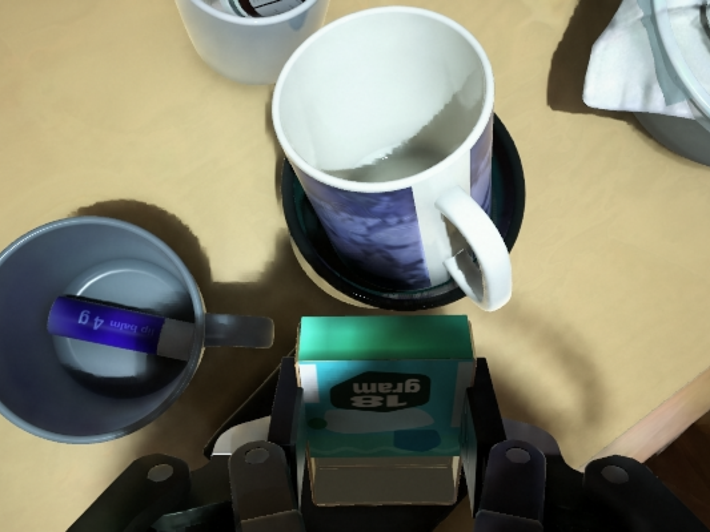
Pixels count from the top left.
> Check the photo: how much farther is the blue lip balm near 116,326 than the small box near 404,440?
5.8 inches
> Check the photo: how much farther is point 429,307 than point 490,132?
1.7 inches
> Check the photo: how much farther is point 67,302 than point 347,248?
2.1 inches
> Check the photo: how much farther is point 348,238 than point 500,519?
5.8 inches
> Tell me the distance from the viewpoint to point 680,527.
5.0 inches
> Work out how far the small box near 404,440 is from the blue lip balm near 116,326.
7.7 inches
